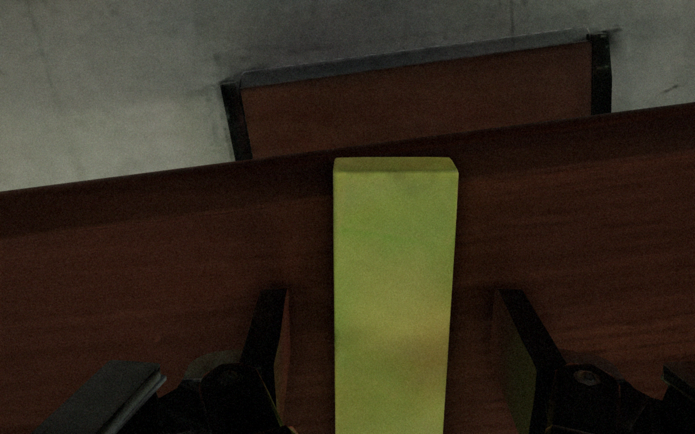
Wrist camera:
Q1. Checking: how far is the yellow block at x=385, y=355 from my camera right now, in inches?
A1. 6.1 in.

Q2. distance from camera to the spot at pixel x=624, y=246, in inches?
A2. Close to 6.4 in.

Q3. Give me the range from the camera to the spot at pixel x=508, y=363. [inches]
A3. 5.7 in.

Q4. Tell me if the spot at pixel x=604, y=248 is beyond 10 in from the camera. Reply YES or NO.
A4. NO

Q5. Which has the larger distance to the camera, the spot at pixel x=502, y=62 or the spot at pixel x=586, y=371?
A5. The spot at pixel x=502, y=62, I'd say.

